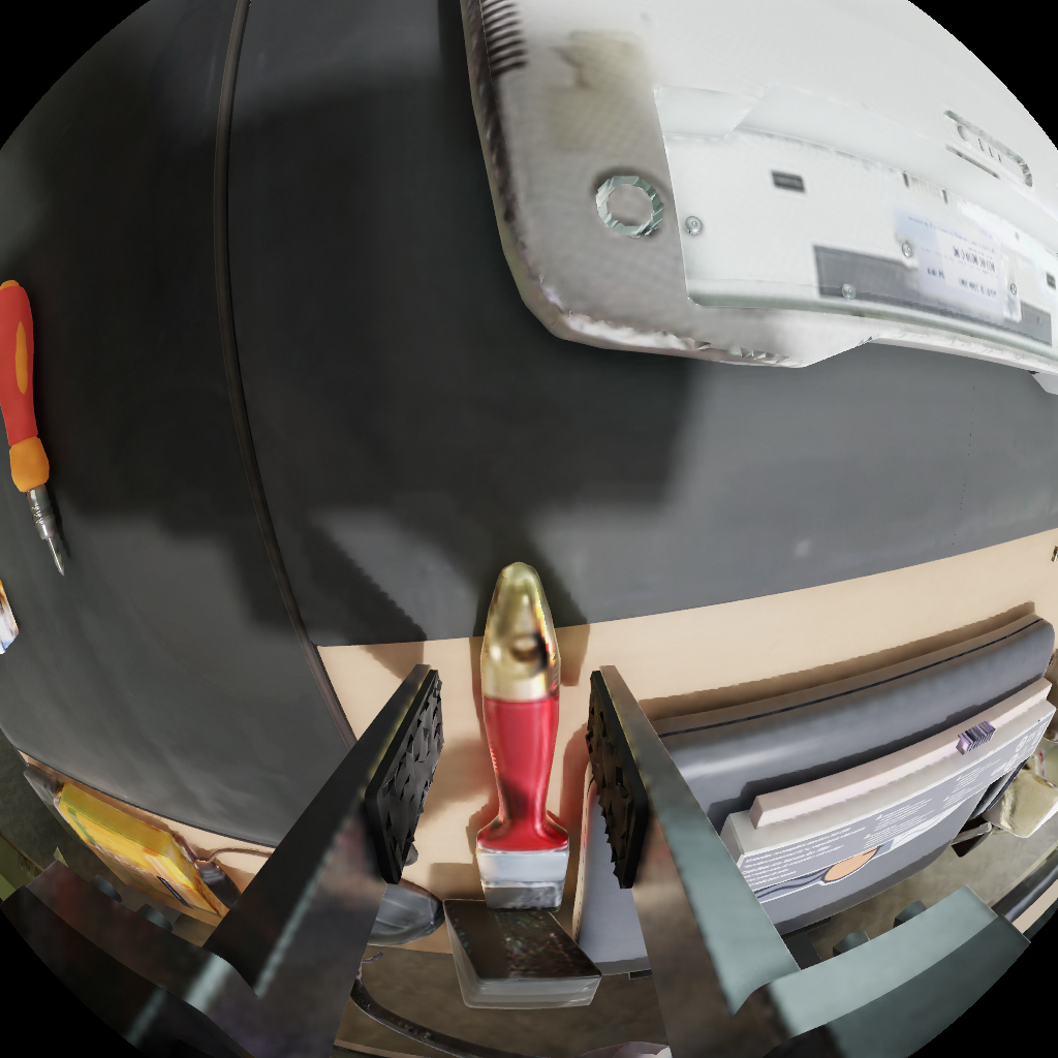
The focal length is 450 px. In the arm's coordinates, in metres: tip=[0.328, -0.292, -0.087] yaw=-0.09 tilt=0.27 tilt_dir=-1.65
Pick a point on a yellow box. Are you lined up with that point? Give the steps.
Yellow box: pixel (134, 848)
Where the gripper would land: (515, 700)
Error right in the image ≈ -0.256 m
Error up in the image ≈ -0.172 m
Image right, in the arm's axes = (cos(yaw), sin(yaw)) = (cos(-0.09), sin(-0.09)) = (0.996, -0.090)
Image up, in the arm's axes = (-sin(yaw), cos(yaw)) = (0.090, 0.996)
Move = error right · image right + error up · image up = -0.256 · (0.996, -0.090) + (-0.172) · (0.090, 0.996) = (-0.270, -0.148) m
New position = tip + move = (0.328, -0.292) + (-0.270, -0.148) = (0.058, -0.440) m
Distance to move = √((-0.270)² + (-0.148)²) = 0.308 m
Lined up (within 0.02 m)? 0.308 ≥ 0.02, so no
